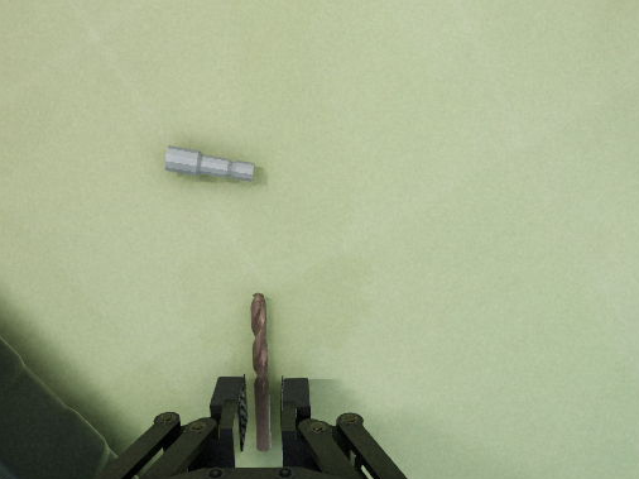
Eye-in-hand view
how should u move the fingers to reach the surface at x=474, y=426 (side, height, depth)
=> 7.4 centimeters to the right, 2.1 centimeters down and 0.8 centimeters forward
